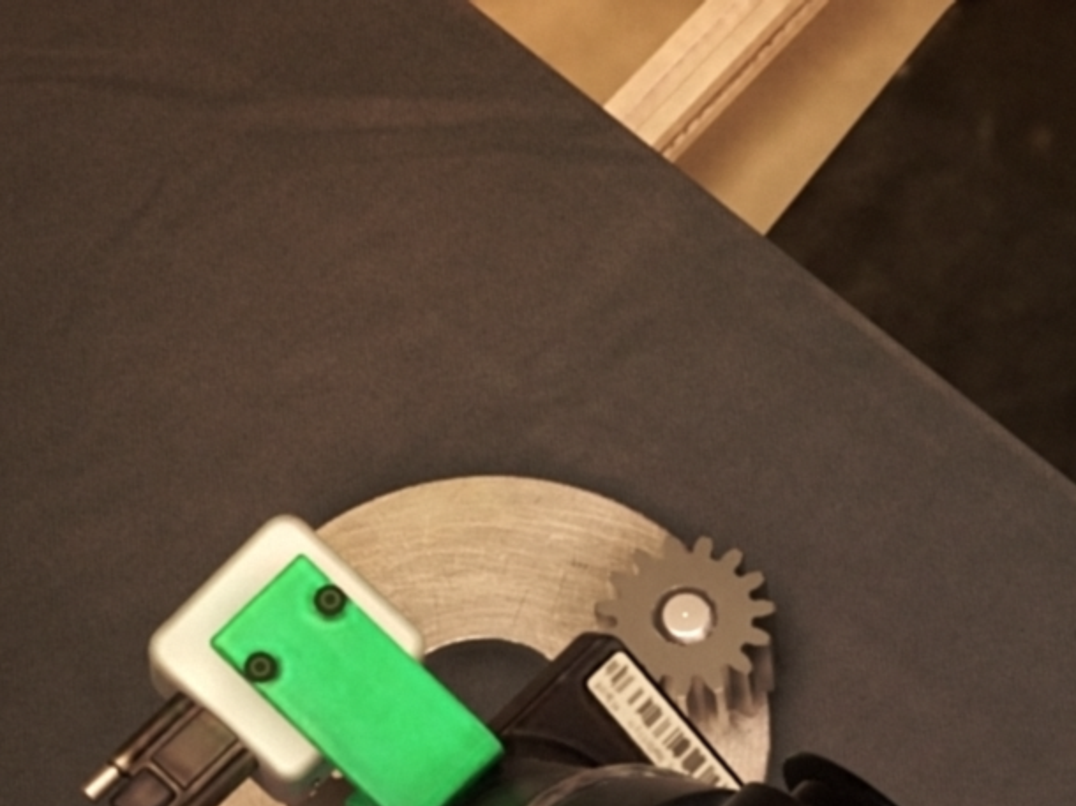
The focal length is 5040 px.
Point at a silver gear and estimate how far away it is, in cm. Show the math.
Location: (731, 662)
Edges: (631, 554), (772, 690)
Apparent span = √((772 - 631)² + (690 - 554)²) = 196 px
Real span ≈ 4.7 cm
Distance from the camera = focal length · real span / apparent span = 5040 · 4.7 / 196 = 120.9 cm
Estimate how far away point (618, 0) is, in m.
2.340
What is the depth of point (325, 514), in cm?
122.6
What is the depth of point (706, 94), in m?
2.176
